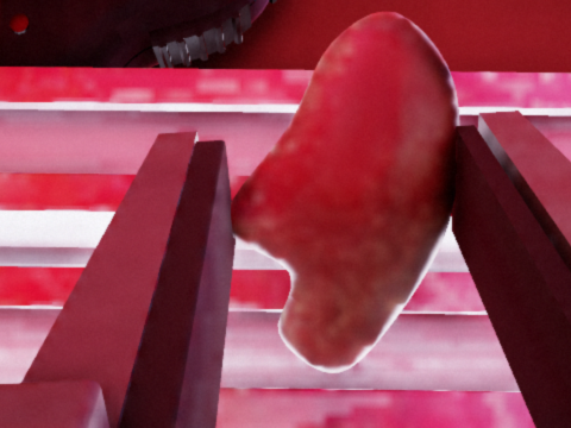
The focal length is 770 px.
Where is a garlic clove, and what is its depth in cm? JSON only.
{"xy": [365, 184], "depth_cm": 7.8}
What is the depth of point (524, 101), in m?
0.13
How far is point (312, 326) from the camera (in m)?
0.08
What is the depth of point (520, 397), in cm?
11.9
